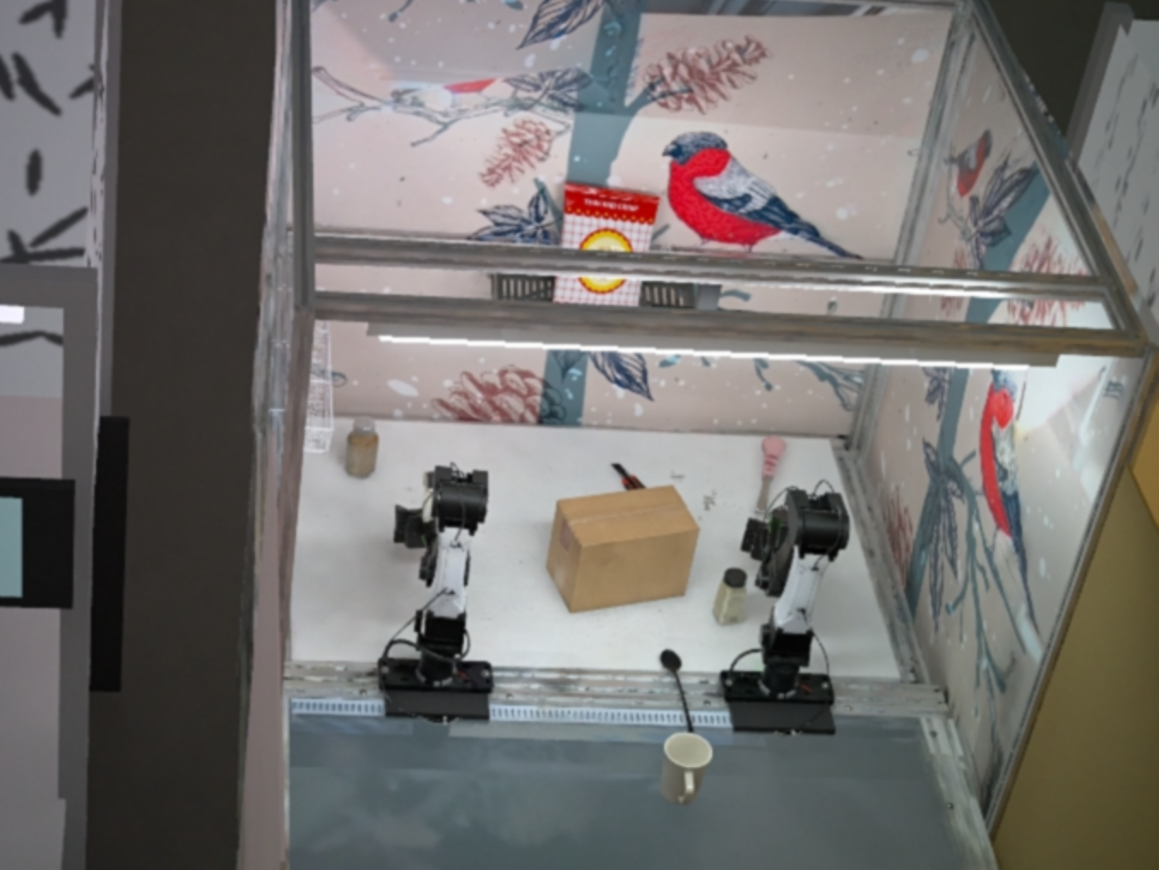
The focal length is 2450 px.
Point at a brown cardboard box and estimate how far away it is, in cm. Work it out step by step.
Pixel: (588, 571)
Edge pixels: (548, 558), (698, 538)
Apparent size = √((698 - 548)² + (558 - 538)²) = 151 px
Actual size ≈ 28.1 cm
Depth = focal length × actual size / apparent size = 2450 × 28.1 / 151 = 455.9 cm
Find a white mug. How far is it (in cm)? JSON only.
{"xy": [692, 759], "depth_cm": 412.5}
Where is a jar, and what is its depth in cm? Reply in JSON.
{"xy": [363, 458], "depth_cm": 468.1}
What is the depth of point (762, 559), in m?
4.404
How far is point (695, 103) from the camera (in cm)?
453.2
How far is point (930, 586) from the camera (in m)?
4.519
